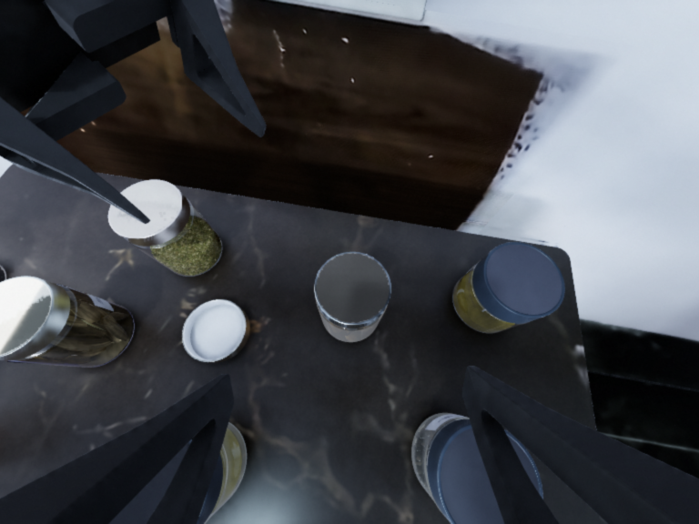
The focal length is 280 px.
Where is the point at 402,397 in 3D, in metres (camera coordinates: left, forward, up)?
(-0.067, 0.348, -0.167)

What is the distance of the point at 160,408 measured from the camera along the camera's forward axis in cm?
34.1

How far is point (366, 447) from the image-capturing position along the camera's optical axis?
1.072 ft

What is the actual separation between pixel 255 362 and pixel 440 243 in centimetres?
31.1

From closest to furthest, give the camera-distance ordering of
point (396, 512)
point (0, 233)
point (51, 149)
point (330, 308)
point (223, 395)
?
point (223, 395)
point (51, 149)
point (330, 308)
point (396, 512)
point (0, 233)

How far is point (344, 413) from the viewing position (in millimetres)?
340

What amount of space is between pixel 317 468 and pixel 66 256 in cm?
45.0

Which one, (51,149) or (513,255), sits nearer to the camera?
(51,149)

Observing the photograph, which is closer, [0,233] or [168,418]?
[168,418]

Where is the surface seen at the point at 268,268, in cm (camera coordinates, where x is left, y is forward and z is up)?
(11.6, 41.3, -1.1)

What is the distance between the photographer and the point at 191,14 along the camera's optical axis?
0.15 metres

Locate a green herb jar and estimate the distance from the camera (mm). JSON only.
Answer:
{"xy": [197, 256], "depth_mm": 371}

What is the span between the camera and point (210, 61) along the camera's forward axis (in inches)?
7.81

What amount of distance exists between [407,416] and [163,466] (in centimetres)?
32.4

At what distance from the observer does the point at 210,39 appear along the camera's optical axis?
6.39 inches

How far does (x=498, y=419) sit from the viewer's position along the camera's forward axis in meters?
0.08

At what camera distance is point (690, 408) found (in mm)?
1018

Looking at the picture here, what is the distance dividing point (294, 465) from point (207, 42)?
0.39 metres
